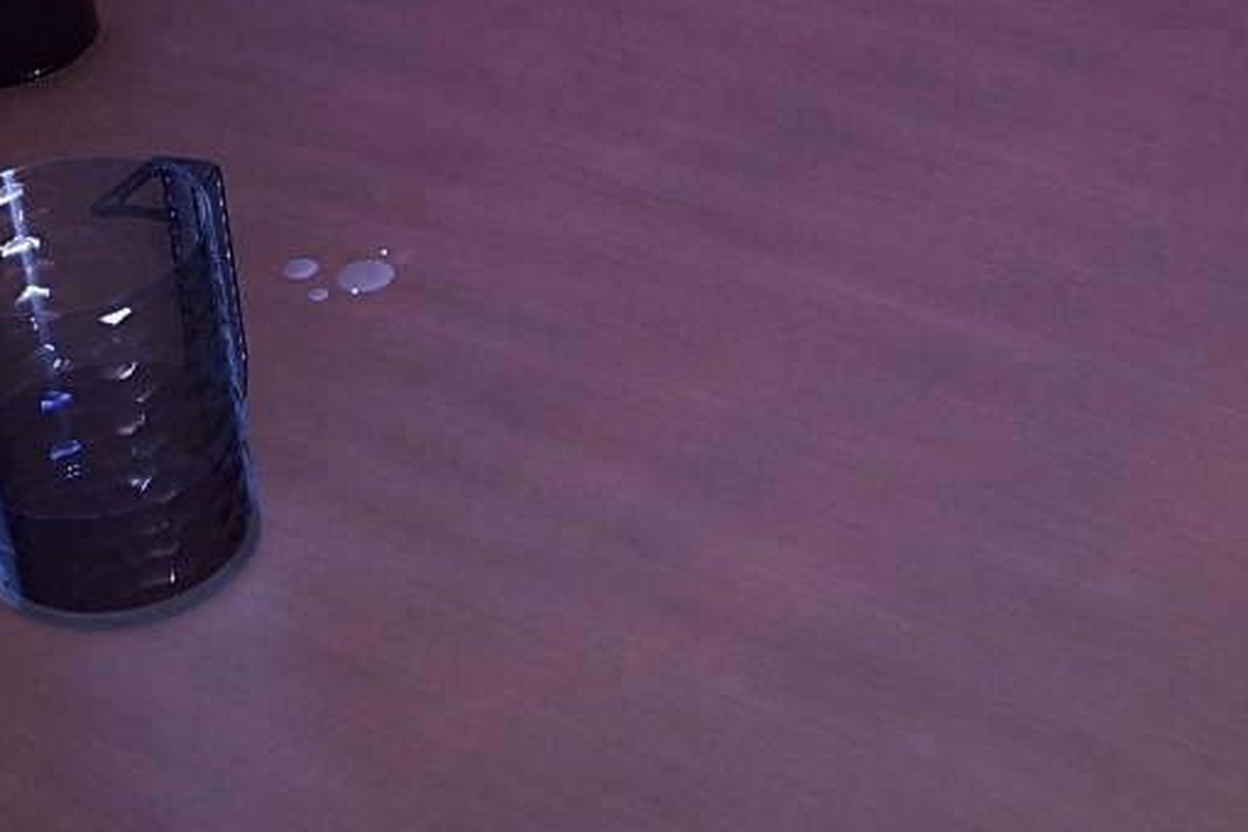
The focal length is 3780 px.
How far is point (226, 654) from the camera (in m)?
0.939
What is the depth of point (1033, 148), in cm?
109.4
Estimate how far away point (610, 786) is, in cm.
87.8
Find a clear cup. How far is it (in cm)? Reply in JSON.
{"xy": [77, 358], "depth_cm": 90.5}
